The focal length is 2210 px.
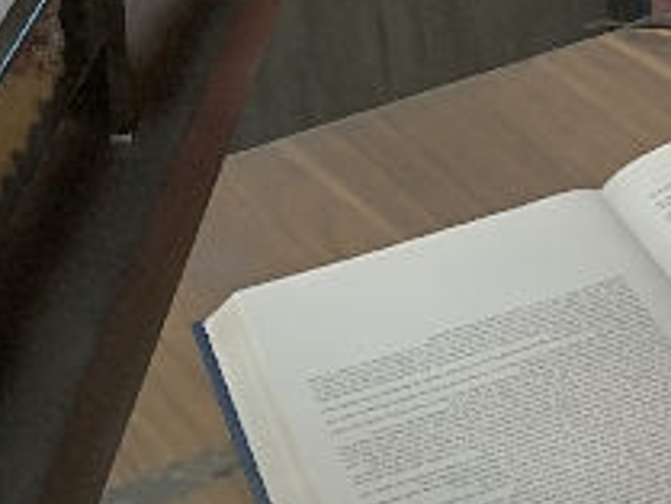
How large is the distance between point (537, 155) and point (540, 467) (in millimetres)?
256

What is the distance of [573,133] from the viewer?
0.946 metres

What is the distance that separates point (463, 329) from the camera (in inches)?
30.72

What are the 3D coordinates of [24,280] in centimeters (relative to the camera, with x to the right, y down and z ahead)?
(-3.3, 0.3, 23.7)

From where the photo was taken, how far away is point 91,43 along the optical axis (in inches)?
10.20

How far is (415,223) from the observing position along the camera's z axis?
892mm

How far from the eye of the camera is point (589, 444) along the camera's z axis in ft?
2.313

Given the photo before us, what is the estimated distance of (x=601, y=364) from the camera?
2.436ft

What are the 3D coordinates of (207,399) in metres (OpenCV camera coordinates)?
(-0.045, 0.052, 0.796)

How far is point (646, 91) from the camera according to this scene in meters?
0.973

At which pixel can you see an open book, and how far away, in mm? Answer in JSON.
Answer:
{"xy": [425, 428], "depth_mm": 733}

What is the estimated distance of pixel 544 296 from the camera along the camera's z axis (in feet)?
2.582
